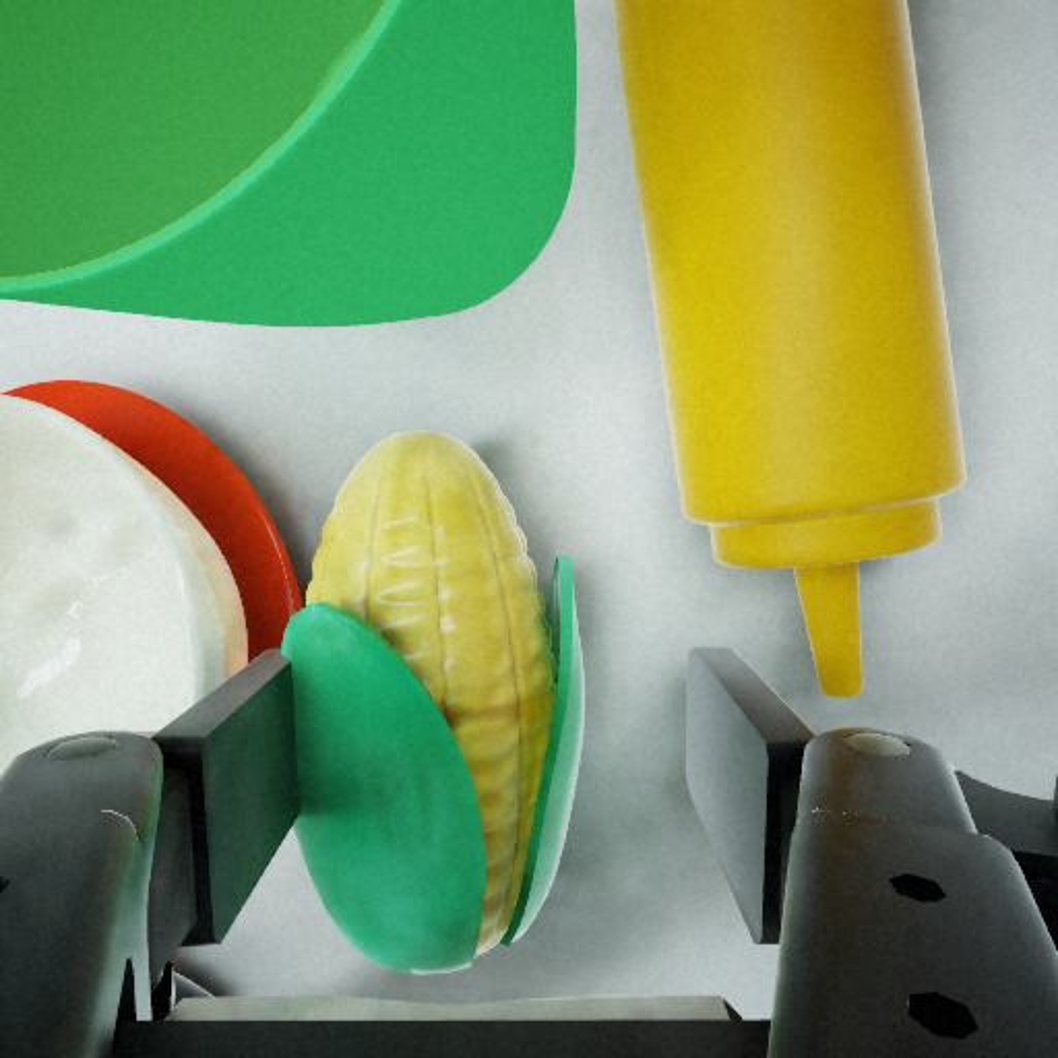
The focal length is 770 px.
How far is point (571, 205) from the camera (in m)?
0.127
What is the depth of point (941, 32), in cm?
11.0
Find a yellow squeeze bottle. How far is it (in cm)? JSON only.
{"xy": [780, 317], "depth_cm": 8.6}
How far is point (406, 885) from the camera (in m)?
0.100
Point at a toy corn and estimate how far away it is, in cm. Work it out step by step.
Location: (480, 773)
Edges: (416, 432), (454, 971)
Size in pixels = √((454 - 416)² + (971 - 432)²) = 540 px
Real size ≈ 7.5 cm
Distance = focal length × real size / size in pixels = 770 × 7.5 / 540 = 10.7 cm
